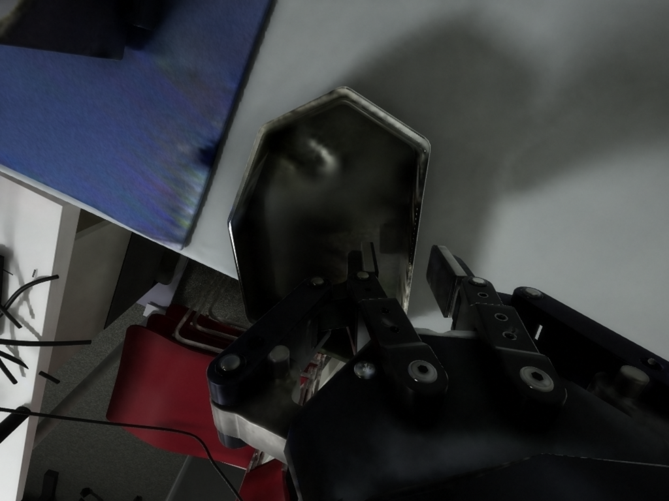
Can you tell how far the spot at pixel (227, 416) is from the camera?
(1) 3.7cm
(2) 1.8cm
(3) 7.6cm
(3) 7.6cm
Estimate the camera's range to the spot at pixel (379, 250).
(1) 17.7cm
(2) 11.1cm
(1) 17.7cm
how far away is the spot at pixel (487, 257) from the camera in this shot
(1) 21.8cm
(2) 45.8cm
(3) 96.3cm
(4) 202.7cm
(1) 21.8cm
